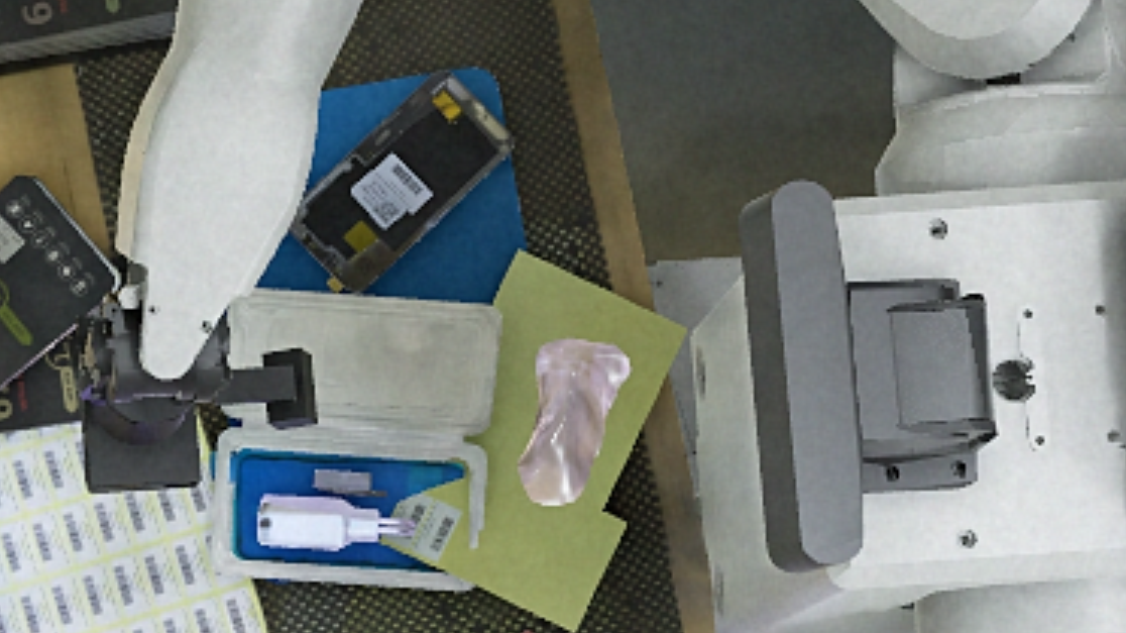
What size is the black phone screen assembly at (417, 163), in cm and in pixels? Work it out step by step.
Actual span ≈ 14.5 cm
Opposite edges: (317, 260), (481, 103)
Apparent span = √((481 - 317)² + (260 - 103)²) = 227 px
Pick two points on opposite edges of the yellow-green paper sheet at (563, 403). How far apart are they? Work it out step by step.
Actual span ≈ 20.4 cm
Opposite edges: (478, 584), (616, 294)
Apparent span = √((616 - 478)² + (584 - 294)²) = 321 px
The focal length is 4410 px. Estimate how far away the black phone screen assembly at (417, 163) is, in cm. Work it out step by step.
Distance = focal length × actual span / apparent span = 4410 × 14.5 / 227 = 281.7 cm
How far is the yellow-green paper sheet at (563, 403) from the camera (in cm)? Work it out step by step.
Distance = focal length × actual span / apparent span = 4410 × 20.4 / 321 = 280.3 cm
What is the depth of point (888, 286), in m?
2.07
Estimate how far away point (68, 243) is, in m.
2.76
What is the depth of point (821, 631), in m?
2.37
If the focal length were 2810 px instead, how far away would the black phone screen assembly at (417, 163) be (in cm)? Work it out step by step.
Distance = focal length × actual span / apparent span = 2810 × 14.5 / 227 = 179.5 cm
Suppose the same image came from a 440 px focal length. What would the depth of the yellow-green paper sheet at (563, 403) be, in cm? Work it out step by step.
Distance = focal length × actual span / apparent span = 440 × 20.4 / 321 = 28.0 cm
